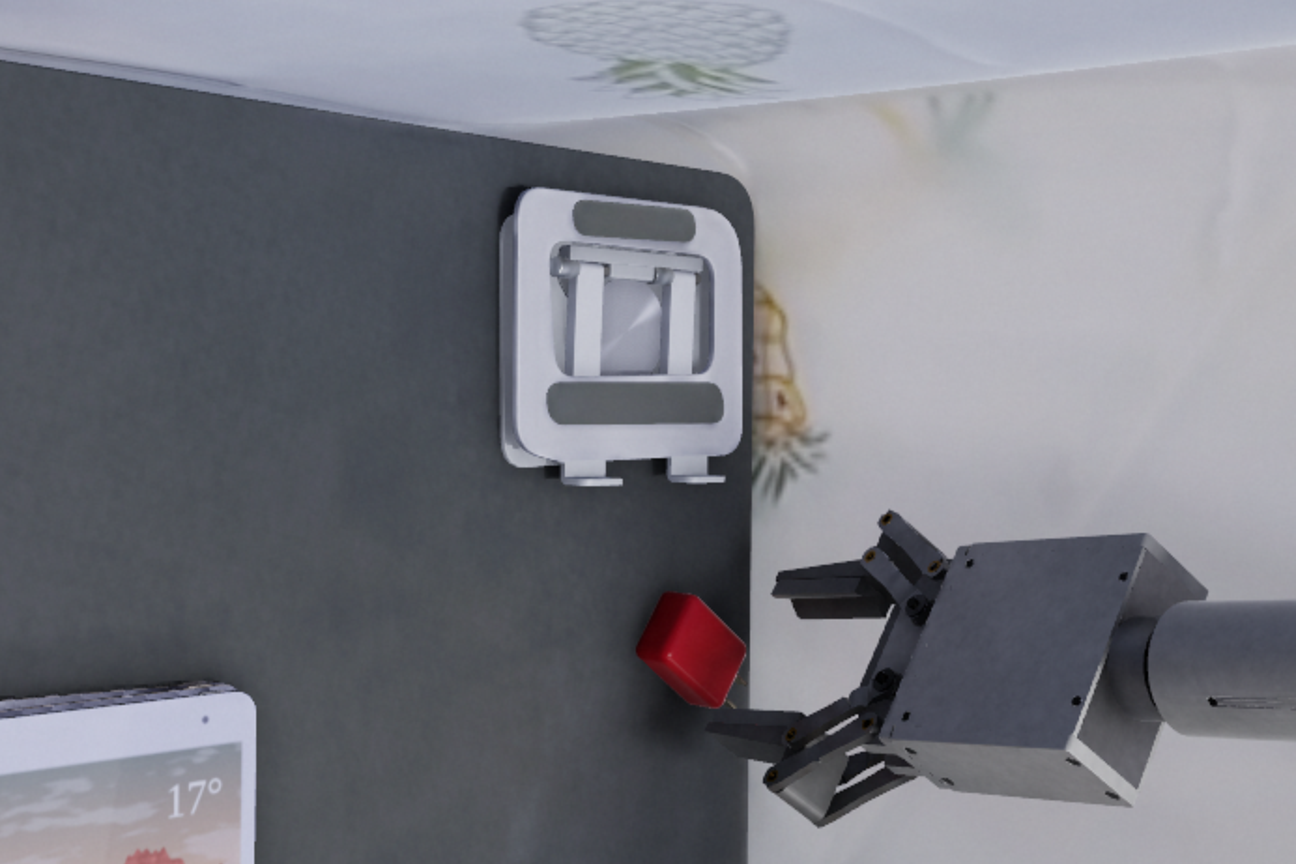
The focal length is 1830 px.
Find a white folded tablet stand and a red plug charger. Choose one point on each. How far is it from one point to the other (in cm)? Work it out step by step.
White folded tablet stand: pixel (573, 382), depth ≈ 78.8 cm
Red plug charger: pixel (683, 633), depth ≈ 82.7 cm
Offset across the image ≈ 12.4 cm
Depth offset = 82.7 − 78.8 = 3.9 cm
Straight-line distance = √(offset across the image² + depth offset²) = √(12.4² + 3.9²) = 13.0 cm
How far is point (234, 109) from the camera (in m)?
0.691
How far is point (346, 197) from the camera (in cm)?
72.7
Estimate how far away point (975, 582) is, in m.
0.716
